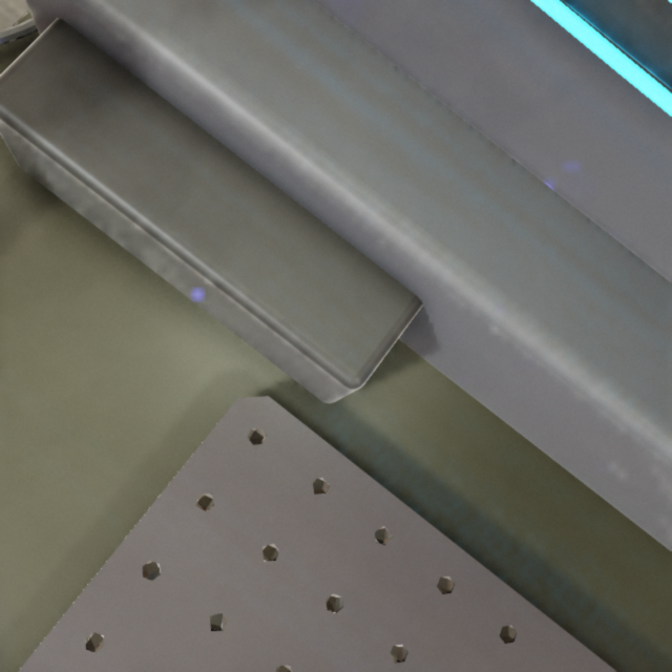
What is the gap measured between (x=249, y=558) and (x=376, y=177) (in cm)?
12.2

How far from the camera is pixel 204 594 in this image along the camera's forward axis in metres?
0.239

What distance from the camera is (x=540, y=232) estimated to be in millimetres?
203

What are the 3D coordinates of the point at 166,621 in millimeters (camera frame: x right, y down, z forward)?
(-51, 85, 236)

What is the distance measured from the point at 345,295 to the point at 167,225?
0.170 ft

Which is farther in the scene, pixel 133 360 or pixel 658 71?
pixel 133 360

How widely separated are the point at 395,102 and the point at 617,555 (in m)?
0.175

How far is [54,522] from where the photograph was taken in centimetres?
24.8

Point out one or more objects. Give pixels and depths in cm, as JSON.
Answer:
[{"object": "grey rectangular box", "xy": [266, 269], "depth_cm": 21.5}]

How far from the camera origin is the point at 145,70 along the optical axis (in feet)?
0.688

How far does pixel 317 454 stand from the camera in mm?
251

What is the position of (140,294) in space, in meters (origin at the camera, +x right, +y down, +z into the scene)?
(-0.065, -0.014, 0.263)

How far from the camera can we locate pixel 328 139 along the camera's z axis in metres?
0.198

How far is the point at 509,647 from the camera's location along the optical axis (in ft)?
0.821

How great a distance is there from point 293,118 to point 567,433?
0.122m

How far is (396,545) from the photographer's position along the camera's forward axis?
0.820 ft

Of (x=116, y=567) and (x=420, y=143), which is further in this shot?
(x=116, y=567)

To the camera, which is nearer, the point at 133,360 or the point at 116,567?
the point at 116,567
